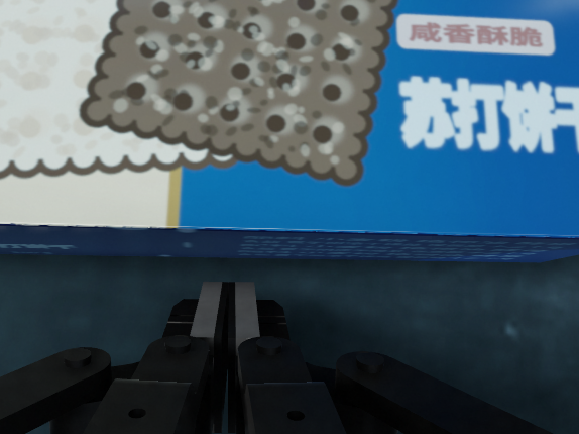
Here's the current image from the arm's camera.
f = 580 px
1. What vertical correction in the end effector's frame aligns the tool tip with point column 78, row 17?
Up: 7.8 centimetres
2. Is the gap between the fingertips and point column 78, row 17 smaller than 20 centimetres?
Yep
